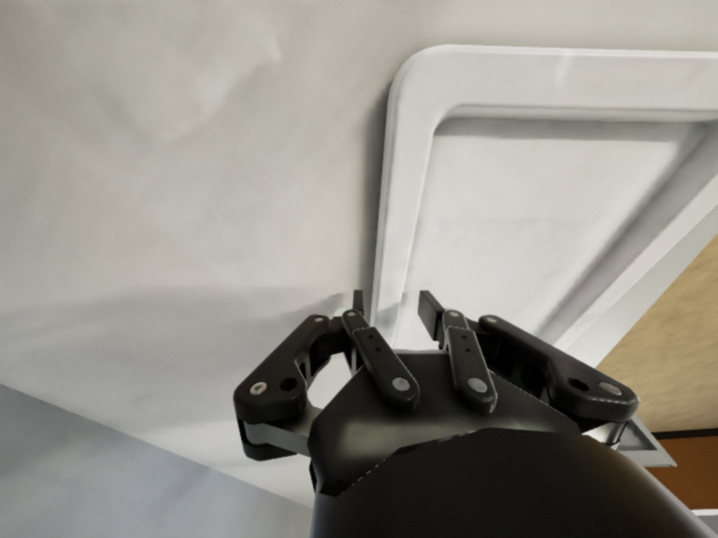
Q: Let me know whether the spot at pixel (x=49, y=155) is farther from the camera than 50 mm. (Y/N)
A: Y
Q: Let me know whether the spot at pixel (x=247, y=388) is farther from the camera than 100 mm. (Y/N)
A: N
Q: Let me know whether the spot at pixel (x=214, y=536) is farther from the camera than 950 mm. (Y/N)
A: N
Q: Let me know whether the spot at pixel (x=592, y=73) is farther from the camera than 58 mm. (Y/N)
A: Y
